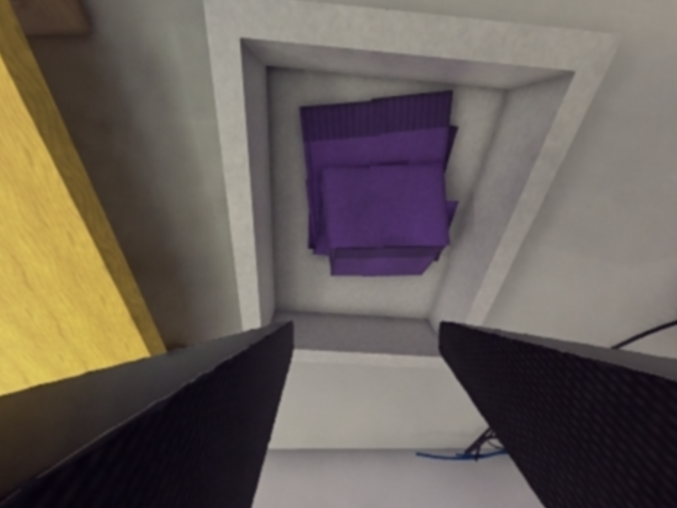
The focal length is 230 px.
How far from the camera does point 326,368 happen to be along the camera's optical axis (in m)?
0.426

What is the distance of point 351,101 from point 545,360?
25.3 cm

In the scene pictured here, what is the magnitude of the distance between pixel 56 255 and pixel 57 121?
0.111 m

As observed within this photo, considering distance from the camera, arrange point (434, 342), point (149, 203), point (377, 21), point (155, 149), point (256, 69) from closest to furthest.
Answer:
point (377, 21)
point (256, 69)
point (155, 149)
point (149, 203)
point (434, 342)

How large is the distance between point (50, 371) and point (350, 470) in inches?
22.44

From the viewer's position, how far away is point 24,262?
7.54 inches

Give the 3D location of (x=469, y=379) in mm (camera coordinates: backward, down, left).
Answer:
(-73, 38, -40)

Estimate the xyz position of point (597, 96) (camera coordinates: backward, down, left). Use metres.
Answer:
(-0.239, -0.162, -0.264)

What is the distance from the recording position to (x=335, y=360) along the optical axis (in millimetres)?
304

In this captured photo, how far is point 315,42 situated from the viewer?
0.498 ft

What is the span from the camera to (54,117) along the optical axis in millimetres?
154

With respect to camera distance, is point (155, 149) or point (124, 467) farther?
point (155, 149)

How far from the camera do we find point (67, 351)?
0.799ft

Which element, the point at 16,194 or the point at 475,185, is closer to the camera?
the point at 16,194

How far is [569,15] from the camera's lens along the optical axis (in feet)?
0.681

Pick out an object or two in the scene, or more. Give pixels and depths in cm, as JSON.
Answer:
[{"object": "trousers", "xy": [351, 194], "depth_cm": 24.0}, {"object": "tub", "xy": [494, 101], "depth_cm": 23.3}]

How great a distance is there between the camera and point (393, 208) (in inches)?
9.45

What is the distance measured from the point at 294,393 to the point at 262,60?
1.701ft
